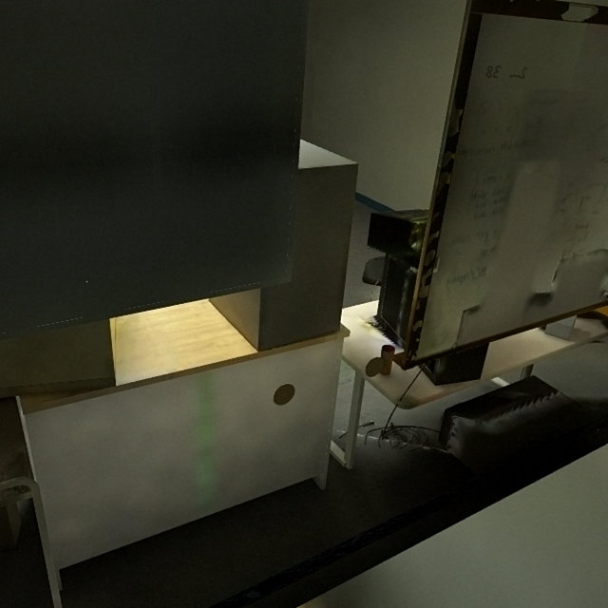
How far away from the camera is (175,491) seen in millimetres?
2306

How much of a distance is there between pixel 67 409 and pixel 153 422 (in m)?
0.31

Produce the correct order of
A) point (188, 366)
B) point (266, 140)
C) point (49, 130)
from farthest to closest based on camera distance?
point (188, 366), point (266, 140), point (49, 130)

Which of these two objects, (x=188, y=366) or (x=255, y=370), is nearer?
(x=188, y=366)

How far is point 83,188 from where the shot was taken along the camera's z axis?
1.25 metres

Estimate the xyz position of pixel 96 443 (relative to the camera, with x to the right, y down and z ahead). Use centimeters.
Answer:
(-72.3, 48.5, 201.5)

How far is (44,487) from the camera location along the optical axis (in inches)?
78.31

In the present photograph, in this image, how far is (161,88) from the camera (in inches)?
48.95

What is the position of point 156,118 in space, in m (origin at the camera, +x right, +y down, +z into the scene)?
(-0.323, -0.406, 1.264)

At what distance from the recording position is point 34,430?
1874 mm

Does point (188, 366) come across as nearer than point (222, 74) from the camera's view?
No

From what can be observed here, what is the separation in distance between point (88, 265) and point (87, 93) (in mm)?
376

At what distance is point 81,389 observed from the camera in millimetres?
1893

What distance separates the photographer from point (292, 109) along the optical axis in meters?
1.43

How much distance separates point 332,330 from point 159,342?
0.68m

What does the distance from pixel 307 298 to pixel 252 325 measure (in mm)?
231

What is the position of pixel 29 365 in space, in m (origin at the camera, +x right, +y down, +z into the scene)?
(-0.854, 0.191, 1.802)

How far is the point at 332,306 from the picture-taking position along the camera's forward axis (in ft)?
7.49

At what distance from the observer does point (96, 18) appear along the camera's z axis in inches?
44.16

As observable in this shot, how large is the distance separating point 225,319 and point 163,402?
1.470 ft

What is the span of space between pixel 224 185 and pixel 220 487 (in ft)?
4.83

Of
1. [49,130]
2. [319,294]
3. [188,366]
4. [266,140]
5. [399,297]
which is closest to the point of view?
[49,130]
